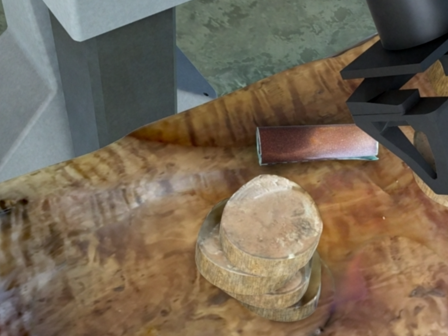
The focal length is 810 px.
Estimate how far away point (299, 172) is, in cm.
69.7
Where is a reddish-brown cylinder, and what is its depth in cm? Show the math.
Pixel: (283, 149)
Edges: (316, 125), (318, 160)
Size in pixels = √((318 − 316)² + (160 − 125)²) = 35 px
True size ≈ 3.0 cm
Depth = focal length × true size ÷ size in pixels = 810 × 3.0 ÷ 35 = 69.4 cm
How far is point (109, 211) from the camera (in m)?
0.661
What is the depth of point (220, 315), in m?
0.617
